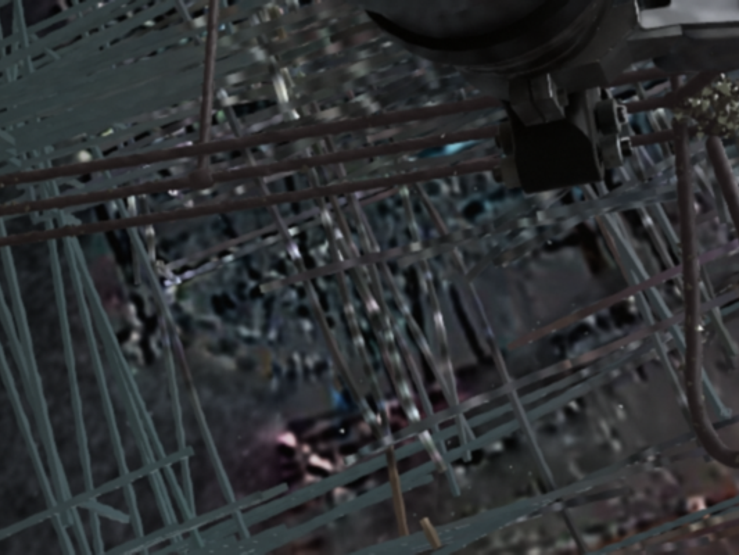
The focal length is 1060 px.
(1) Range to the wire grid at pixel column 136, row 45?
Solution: 52.0 centimetres
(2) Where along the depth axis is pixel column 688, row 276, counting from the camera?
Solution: 38.1 centimetres
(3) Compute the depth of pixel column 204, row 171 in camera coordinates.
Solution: 43.2 centimetres
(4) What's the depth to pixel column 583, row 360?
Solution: 55.4 centimetres
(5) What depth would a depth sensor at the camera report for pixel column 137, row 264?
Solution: 79.5 centimetres
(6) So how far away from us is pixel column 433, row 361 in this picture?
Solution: 69.3 centimetres
